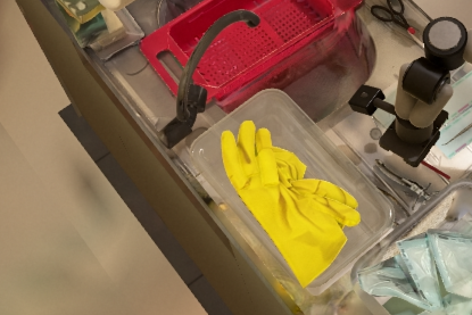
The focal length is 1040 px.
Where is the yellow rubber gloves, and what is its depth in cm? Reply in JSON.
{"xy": [295, 208], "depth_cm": 149.0}
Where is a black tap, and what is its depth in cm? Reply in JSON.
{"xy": [173, 134], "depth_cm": 163.0}
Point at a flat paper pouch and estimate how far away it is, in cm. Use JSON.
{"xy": [471, 115], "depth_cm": 171.7}
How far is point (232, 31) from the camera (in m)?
1.916
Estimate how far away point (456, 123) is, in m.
1.712
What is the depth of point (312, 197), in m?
1.502
